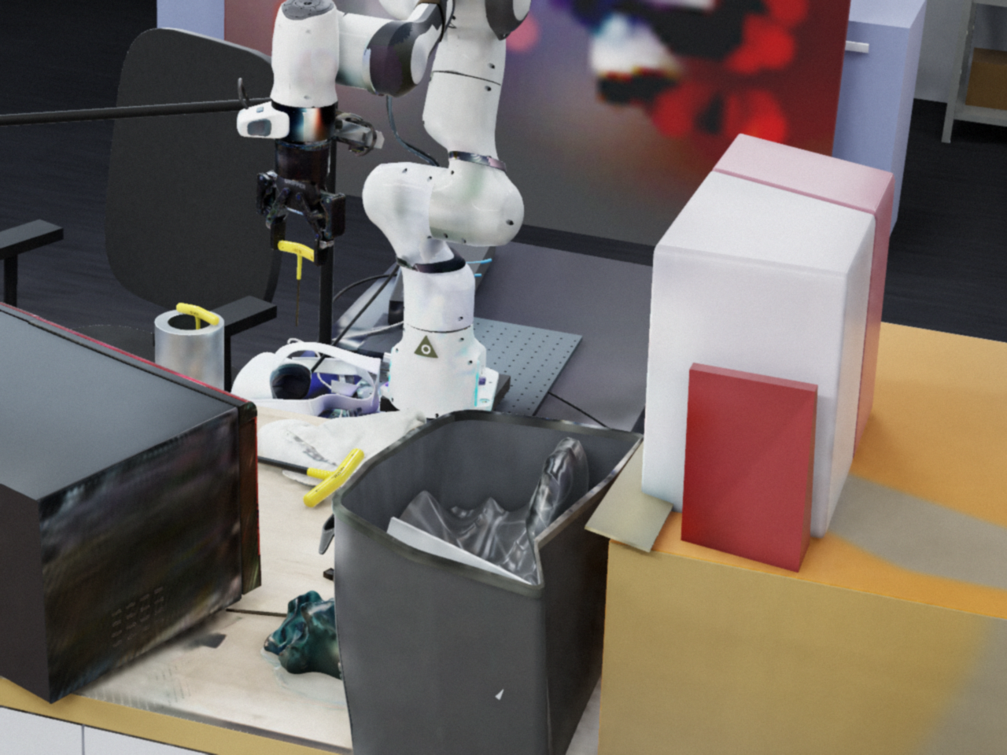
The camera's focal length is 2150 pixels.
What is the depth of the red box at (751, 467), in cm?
220.0
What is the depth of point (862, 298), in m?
2.283
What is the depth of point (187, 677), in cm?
253.1
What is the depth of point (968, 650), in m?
2.147
